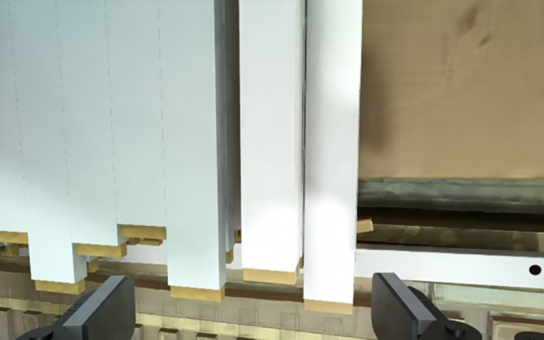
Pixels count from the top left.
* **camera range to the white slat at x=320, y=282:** 179 millimeters
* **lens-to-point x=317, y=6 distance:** 164 millimeters
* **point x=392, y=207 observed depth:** 356 millimeters
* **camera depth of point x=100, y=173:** 176 millimeters
